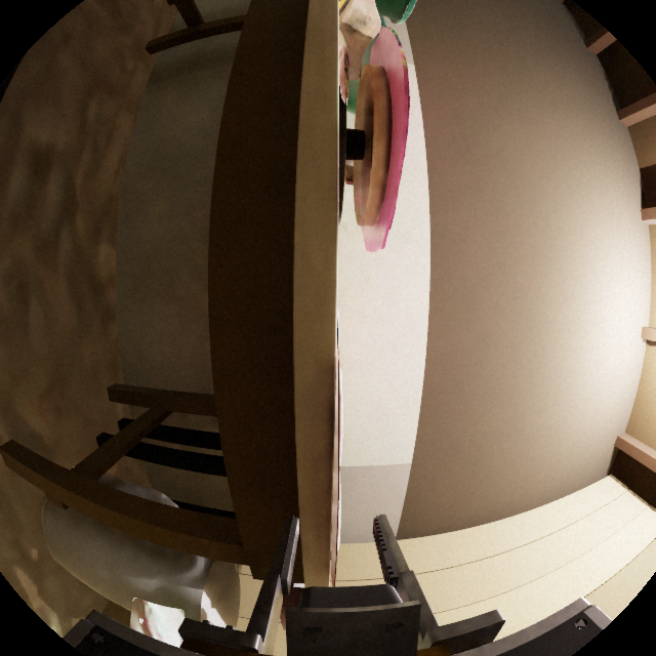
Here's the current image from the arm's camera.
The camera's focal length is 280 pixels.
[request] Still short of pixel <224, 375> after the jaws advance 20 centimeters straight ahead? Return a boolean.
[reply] false
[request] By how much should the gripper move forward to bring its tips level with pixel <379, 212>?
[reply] 23.3 centimeters
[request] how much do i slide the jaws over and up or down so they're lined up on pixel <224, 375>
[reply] 9.7 centimeters left, 8.0 centimeters up
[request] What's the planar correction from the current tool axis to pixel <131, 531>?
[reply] 34.0 centimeters left, 21.9 centimeters down
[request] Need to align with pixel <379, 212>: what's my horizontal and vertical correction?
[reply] 7.2 centimeters right, 30.4 centimeters up
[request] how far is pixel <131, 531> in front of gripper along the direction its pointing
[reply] 18.3 centimeters
